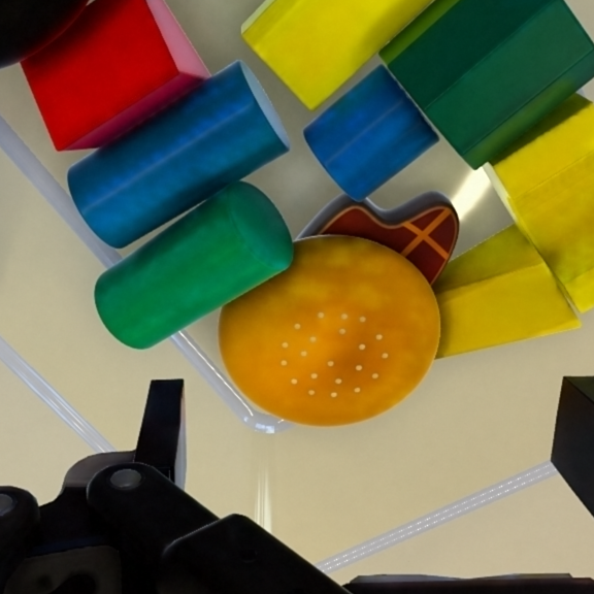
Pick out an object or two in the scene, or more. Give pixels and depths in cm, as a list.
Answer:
- green cylinder block (202, 261): 20.9 cm
- blue cylinder (104, 191): 20.7 cm
- orange toy bun (371, 356): 23.5 cm

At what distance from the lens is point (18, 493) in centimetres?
10.7

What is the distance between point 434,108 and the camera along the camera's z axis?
190 mm

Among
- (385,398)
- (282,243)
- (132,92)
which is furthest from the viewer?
(385,398)

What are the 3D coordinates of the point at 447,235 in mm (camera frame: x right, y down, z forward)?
(47, -19, 239)

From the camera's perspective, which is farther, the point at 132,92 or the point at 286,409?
the point at 286,409

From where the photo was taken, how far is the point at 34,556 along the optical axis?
0.103 metres

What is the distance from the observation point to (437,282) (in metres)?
0.252

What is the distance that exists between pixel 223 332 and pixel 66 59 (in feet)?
0.316

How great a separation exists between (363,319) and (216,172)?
0.208 feet

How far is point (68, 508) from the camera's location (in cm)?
11.3

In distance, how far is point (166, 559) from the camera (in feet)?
0.306

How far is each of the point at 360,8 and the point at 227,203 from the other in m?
0.062

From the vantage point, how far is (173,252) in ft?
0.701

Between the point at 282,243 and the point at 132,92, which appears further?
the point at 282,243

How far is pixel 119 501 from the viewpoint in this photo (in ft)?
0.348

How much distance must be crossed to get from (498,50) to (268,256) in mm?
78

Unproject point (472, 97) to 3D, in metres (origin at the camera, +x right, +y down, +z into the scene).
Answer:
(0.043, -0.049, 0.189)
